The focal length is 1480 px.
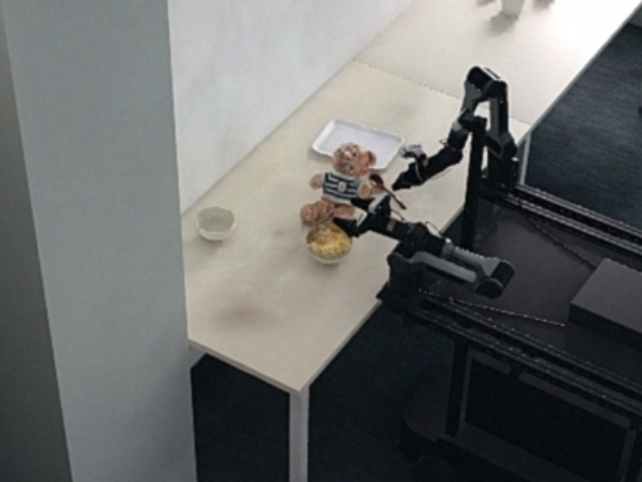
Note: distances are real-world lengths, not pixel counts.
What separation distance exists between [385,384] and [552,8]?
1525 millimetres

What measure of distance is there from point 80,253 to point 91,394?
0.465m

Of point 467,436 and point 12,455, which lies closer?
point 12,455

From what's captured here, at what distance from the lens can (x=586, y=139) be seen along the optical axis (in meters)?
6.077

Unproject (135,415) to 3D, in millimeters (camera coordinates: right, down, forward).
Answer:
(-504, 476, 4009)

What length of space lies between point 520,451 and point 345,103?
1305 mm

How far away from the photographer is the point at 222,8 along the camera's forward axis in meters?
4.309

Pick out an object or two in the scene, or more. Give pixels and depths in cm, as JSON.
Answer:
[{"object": "yellow grain", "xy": [335, 240], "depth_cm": 437.8}, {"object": "white bowl", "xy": [205, 222], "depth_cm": 446.7}, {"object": "brown teddy bear", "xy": [338, 185], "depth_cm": 448.9}]

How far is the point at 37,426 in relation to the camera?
377.0 cm

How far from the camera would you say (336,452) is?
4797 mm

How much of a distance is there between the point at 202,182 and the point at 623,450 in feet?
4.900

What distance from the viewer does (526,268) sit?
4.373 m

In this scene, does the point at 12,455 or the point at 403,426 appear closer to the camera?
the point at 12,455

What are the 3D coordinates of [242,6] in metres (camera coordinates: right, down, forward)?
(-0.233, -0.698, 4.414)

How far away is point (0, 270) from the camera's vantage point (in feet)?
11.278

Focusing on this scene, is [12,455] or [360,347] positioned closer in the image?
[12,455]

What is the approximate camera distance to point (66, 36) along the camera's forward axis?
3100mm

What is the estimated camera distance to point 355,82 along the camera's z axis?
5058 millimetres
